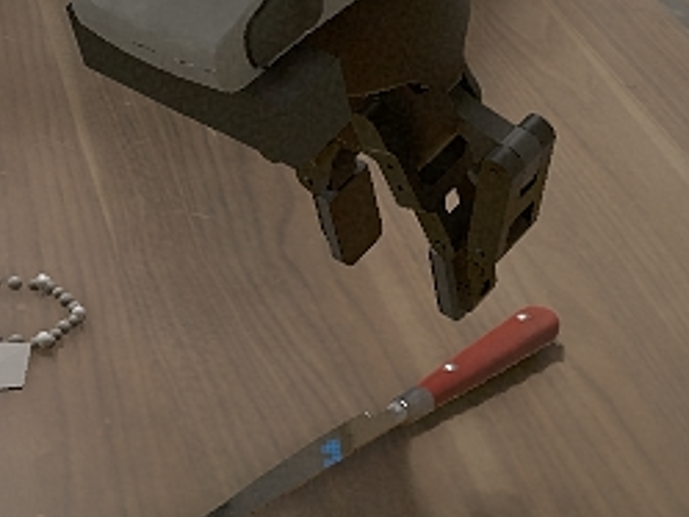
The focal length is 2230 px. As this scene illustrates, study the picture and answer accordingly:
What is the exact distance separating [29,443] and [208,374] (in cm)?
8.6

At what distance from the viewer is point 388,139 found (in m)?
0.730

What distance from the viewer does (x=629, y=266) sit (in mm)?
977

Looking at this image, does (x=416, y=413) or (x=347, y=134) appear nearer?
(x=347, y=134)

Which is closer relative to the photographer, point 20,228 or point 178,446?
point 178,446

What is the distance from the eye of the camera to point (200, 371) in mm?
862

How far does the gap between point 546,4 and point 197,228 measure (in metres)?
0.345

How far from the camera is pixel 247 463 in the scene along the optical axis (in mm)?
812

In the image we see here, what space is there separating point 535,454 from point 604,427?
0.037 m

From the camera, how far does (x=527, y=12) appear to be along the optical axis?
3.995 feet

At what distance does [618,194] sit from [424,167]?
296 millimetres

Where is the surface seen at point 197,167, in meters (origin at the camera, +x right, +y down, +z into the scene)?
(-0.067, -0.042, 1.012)

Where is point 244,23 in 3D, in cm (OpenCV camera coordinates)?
(-2.8, -6.6, 62.6)

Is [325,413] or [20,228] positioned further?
[20,228]

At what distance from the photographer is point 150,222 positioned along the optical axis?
96.2cm

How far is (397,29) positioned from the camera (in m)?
0.683

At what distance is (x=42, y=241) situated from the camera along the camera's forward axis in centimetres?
93.6
